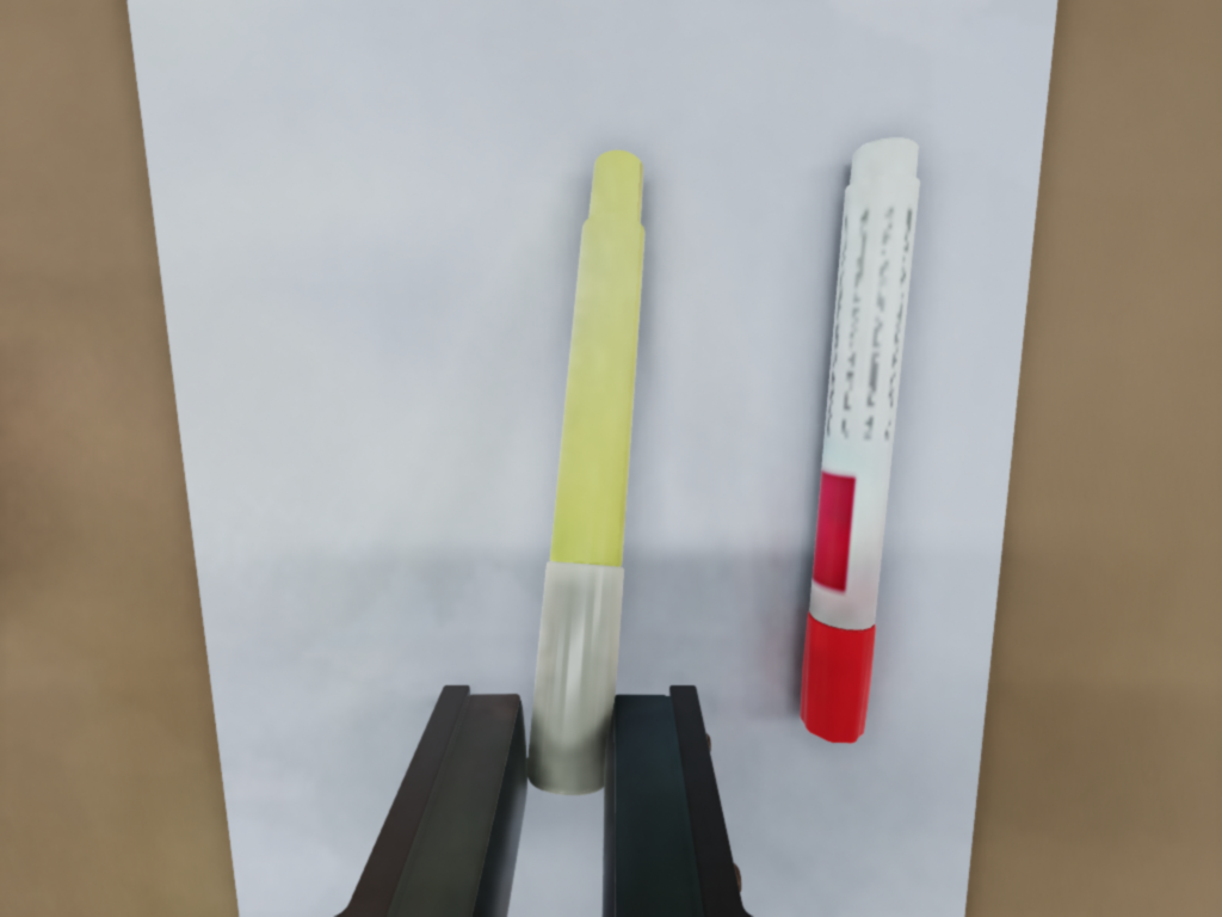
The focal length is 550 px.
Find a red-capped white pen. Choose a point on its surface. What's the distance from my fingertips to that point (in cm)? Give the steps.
Where the fingertips would meet: at (569, 735), depth ≈ 10.6 cm
Red-capped white pen: at (872, 176), depth ≈ 12.0 cm
Ahead = object depth - fingertip depth = 12.0 - 10.6 = 1.4 cm
Right of the fingertips ≈ 6.5 cm
Down from the fingertips ≈ -11.5 cm
Distance = sqrt(ahead^2 + right^2 + down^2) = sqrt(1.4^2 + 6.5^2 + (-11.5)^2) = 13.3 cm
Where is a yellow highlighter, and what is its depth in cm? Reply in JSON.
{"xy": [584, 499], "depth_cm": 10.4}
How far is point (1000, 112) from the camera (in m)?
0.130
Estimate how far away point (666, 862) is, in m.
0.072
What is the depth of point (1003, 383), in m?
0.139
